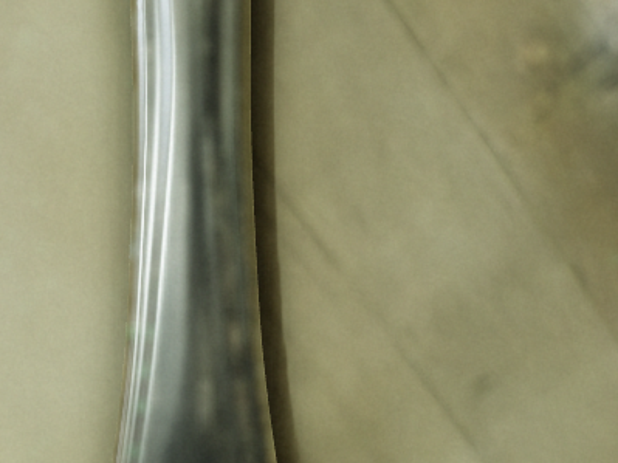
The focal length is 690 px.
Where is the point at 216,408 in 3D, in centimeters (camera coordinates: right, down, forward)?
(-1.1, 2.1, 8.1)

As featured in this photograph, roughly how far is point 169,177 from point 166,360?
0.071ft

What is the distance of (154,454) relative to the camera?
0.268 ft

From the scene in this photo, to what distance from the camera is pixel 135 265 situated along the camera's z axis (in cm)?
8.0

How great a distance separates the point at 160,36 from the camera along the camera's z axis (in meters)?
0.076

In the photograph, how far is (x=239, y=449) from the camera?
83mm

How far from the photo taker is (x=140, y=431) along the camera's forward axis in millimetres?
81

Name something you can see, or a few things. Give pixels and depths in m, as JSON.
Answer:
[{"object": "silver table knife", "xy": [180, 412], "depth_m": 0.081}]

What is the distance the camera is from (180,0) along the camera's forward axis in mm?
75

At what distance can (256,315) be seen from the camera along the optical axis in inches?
3.25

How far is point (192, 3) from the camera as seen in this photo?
75 millimetres

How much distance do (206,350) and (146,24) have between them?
0.037 metres

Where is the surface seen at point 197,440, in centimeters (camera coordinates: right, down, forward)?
(-1.4, 2.5, 8.2)
